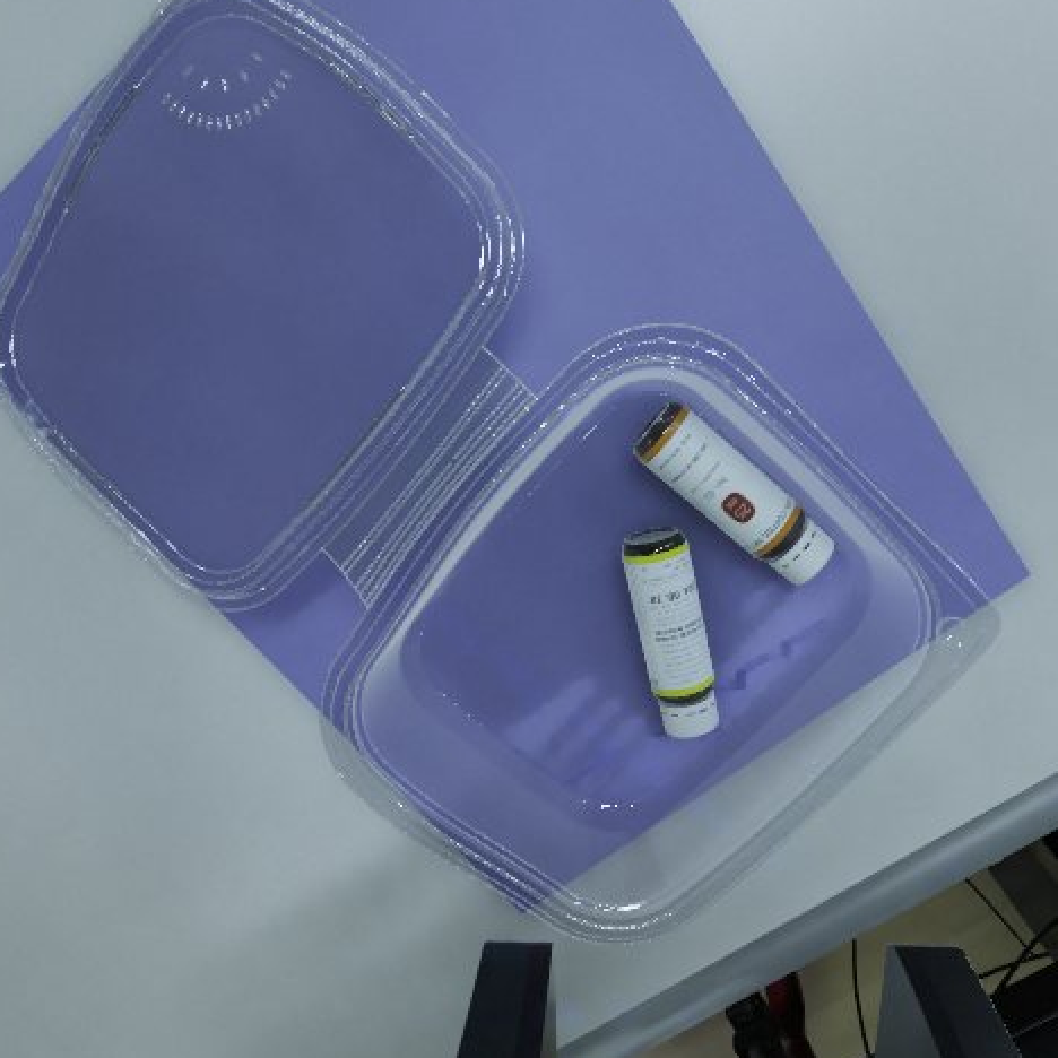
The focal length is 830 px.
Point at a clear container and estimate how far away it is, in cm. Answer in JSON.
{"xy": [308, 243], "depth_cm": 25.7}
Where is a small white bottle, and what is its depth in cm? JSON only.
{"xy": [663, 625], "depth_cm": 29.9}
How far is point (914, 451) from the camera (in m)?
0.305
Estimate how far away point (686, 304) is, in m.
0.288
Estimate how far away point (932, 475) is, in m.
0.308
